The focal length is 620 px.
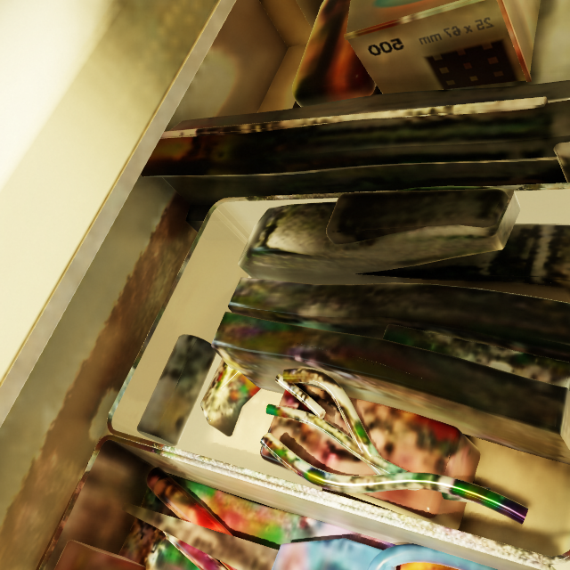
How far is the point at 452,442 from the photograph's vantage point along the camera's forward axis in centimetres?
24.6

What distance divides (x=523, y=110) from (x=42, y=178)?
0.197 meters

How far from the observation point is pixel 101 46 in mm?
206

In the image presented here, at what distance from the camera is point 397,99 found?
12.96 inches

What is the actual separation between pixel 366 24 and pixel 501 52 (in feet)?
0.239

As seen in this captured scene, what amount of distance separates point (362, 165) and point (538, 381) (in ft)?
0.444

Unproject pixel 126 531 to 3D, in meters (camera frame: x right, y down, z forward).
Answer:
(-0.086, 0.133, 0.335)

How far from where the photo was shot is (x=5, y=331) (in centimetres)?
18.3

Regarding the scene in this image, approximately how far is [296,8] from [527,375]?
37.2 cm

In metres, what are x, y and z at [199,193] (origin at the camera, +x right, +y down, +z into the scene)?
(-0.058, -0.062, 0.418)

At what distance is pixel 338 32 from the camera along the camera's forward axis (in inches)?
15.28

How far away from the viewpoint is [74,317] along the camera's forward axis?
37.6cm

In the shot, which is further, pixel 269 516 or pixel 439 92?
pixel 439 92

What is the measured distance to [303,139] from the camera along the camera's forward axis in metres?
0.327

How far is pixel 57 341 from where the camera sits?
1.205ft

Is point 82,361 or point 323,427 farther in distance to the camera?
point 82,361

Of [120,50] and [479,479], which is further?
[479,479]
